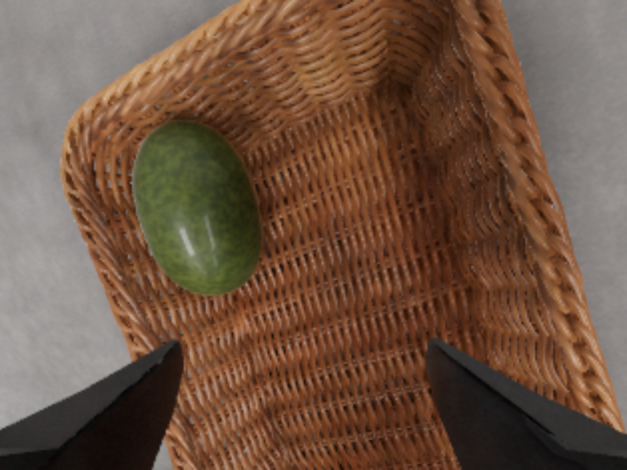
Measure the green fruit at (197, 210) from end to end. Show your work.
Real size ~ 8.2 cm
Edges: (168, 122), (225, 293)
Size in the image = sqrt((225 - 168)**2 + (293 - 122)**2) = 180 px
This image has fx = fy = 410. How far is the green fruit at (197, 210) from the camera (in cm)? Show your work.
Depth = focal length * real size / size in the image = 410 * 8.2 / 180 = 18.7 cm
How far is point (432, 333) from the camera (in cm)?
21.1
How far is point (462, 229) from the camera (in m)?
0.190
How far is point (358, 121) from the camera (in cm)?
20.6
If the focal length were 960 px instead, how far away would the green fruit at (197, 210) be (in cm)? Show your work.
Depth = focal length * real size / size in the image = 960 * 8.2 / 180 = 43.7 cm
